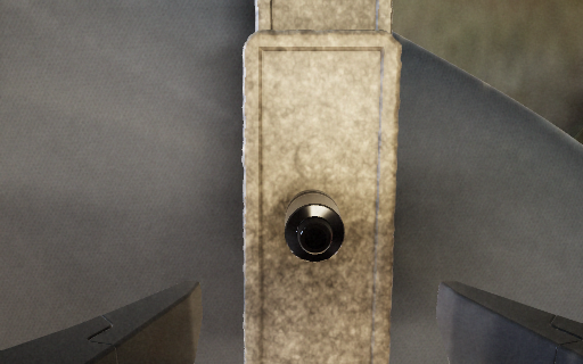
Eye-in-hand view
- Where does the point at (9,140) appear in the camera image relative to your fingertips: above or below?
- Above.
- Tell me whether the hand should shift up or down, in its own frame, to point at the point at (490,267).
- Down.
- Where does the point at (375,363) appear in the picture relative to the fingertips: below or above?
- Below.
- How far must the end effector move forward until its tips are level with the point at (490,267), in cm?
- 10.7 centimeters.
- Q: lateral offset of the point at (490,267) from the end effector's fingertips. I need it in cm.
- Right 8.1 centimeters.
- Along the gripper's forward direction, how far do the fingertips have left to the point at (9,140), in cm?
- 11.6 centimeters.
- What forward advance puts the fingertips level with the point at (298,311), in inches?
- 2.0 inches.
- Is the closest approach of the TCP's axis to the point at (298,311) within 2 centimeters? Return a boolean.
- False
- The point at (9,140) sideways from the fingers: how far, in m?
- Left 0.125 meters.
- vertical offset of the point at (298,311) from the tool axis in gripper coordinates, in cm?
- Down 3.8 centimeters.
